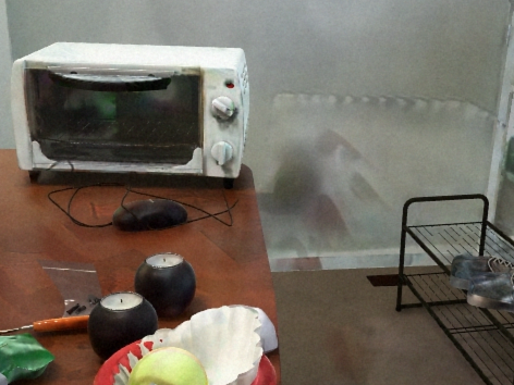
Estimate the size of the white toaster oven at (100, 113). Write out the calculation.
True size: about 37.5 cm
Opposite edges: (10, 111), (249, 118)
Size in the image = sqrt((249 - 10)^2 + (118 - 111)^2) = 239 px
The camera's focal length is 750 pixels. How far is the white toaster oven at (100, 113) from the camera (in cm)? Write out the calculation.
Depth = focal length * true size / size in the image = 750 * 37.5 / 239 = 117.7 cm
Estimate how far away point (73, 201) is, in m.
1.160
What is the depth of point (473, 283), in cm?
186.8
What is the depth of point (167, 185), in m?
1.252
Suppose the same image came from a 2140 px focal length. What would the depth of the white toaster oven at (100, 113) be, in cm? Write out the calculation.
Depth = focal length * true size / size in the image = 2140 * 37.5 / 239 = 335.8 cm
